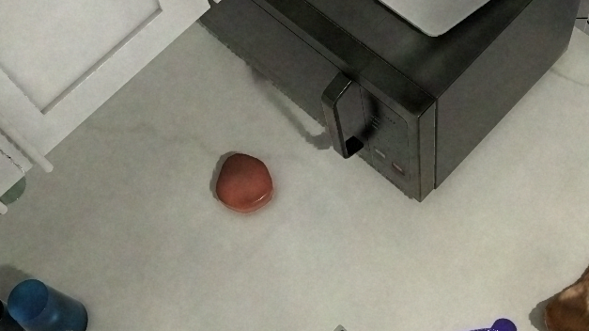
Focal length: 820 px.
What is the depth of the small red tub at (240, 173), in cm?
131.5
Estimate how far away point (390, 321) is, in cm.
121.1
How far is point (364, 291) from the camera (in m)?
1.236
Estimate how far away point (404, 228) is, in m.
1.275
